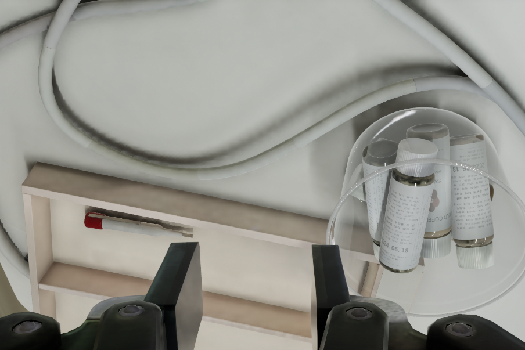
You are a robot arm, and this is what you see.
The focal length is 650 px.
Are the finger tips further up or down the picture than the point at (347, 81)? down
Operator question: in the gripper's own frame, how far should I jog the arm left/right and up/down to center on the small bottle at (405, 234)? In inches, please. 3.0 in right / 2.3 in down
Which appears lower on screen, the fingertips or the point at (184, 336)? the point at (184, 336)
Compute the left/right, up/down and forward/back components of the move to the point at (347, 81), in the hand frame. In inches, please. 1.8 in right / 0.8 in up / 9.2 in forward
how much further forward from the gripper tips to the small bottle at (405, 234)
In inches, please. ~7.3 in
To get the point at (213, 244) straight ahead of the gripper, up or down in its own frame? down
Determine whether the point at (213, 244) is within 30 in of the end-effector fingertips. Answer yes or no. yes
